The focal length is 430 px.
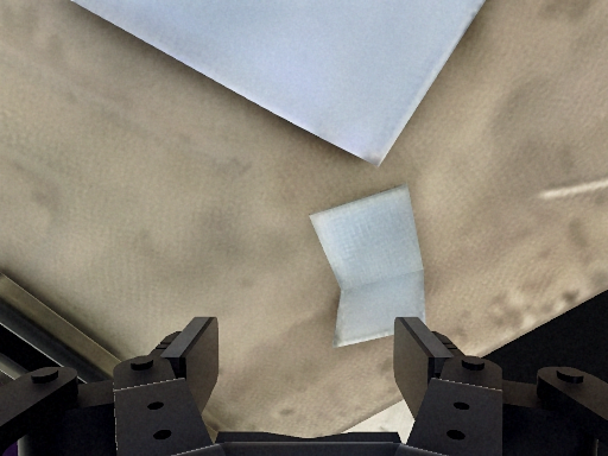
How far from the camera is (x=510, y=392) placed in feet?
0.310

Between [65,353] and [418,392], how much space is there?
15.1 cm

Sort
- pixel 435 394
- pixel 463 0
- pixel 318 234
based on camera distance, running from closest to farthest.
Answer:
pixel 435 394
pixel 463 0
pixel 318 234

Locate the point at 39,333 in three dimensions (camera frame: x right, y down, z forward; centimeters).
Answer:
(-11.1, 4.4, 18.0)

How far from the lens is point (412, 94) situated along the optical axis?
0.140 metres

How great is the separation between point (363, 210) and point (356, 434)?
0.344 ft

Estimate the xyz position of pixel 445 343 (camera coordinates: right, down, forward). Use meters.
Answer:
(0.041, 0.034, 0.125)

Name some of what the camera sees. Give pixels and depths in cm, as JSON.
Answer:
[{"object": "small bent plate", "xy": [392, 268], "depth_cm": 18.0}]

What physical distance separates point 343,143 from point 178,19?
64 mm

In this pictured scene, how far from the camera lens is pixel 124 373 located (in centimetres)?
9.3

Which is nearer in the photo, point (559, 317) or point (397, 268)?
point (397, 268)

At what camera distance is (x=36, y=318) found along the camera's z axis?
0.593 feet

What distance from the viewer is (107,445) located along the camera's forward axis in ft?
0.296

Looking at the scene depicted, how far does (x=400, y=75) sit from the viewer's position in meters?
0.137

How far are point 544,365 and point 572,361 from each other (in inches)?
0.73

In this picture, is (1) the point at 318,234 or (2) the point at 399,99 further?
(1) the point at 318,234

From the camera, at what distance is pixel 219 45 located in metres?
0.133

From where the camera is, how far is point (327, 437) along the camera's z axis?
72 mm
